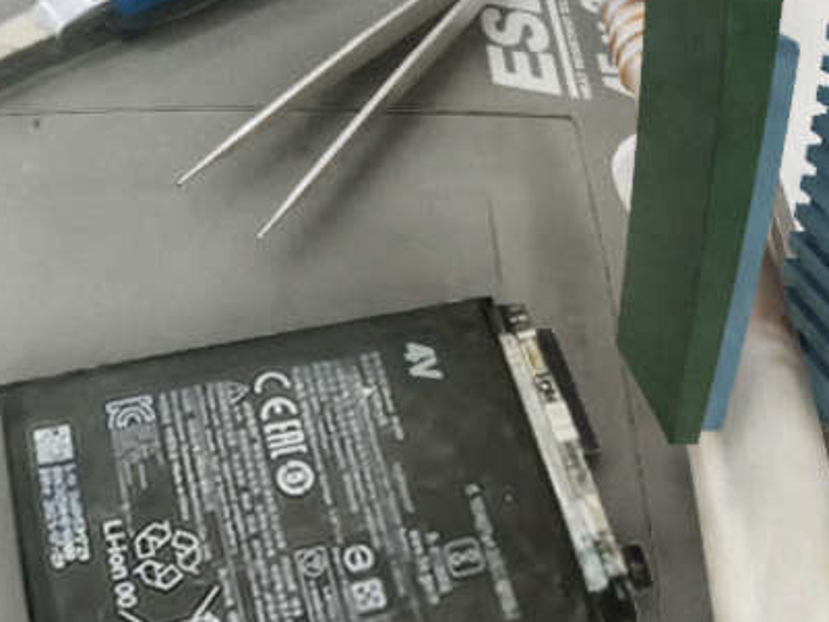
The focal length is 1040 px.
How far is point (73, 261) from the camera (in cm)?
18.4
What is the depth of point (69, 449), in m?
0.159
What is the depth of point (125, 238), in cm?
18.6
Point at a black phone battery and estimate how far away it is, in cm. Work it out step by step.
Pixel: (147, 482)
Opposite edges: (18, 576), (593, 483)
Apparent size = sqrt((593 - 18)^2 + (576 - 483)^2) = 582 px
Physical size ≈ 8.9 cm
Distance = focal length * physical size / apparent size = 1040 * 8.9 / 582 = 15.9 cm
